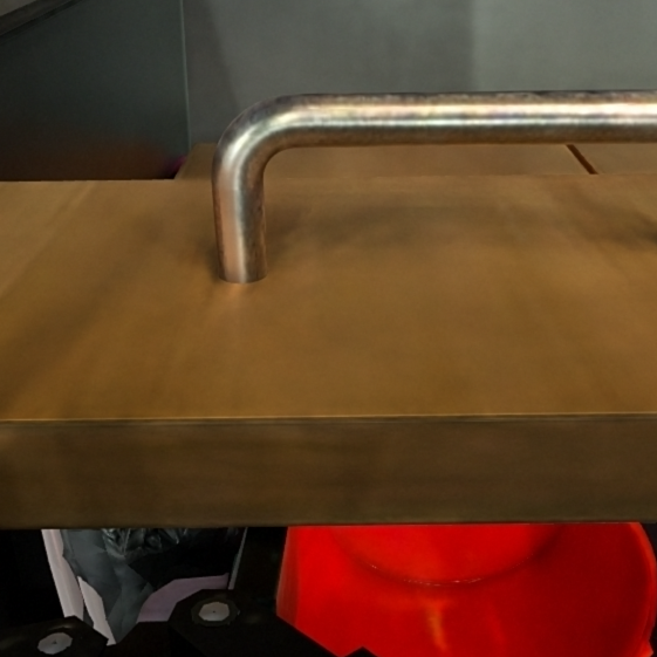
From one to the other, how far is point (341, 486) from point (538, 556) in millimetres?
138

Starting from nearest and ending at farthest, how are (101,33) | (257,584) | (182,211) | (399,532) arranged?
(257,584)
(182,211)
(399,532)
(101,33)

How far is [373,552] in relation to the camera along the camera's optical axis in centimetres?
25.1

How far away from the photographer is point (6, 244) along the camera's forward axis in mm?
189

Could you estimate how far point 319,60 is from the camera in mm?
889

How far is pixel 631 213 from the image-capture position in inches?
7.85

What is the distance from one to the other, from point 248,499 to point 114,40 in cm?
52.2

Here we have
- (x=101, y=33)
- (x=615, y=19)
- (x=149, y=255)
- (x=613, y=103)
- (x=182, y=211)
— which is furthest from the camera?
(x=615, y=19)

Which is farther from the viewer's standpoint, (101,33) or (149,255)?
(101,33)

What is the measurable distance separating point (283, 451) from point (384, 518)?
1.9 centimetres

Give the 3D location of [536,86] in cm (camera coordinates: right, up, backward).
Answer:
(21.3, 24.7, -89.7)

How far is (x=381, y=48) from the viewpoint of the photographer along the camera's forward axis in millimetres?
882

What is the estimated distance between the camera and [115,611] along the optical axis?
24.1cm

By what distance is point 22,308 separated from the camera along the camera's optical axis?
160 mm

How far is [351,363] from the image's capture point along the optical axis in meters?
0.140

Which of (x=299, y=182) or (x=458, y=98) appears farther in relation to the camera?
(x=299, y=182)

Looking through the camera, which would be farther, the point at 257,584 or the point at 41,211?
the point at 41,211

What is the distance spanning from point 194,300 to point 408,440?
0.055 m

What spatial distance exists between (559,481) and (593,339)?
0.091 ft

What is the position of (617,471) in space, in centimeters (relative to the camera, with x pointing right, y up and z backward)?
(4.2, -2.1, -12.9)

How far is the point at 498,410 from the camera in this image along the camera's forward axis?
12.7 centimetres

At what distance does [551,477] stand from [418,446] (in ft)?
0.067

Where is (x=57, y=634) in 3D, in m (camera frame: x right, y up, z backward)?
(-0.032, -0.036, -0.106)
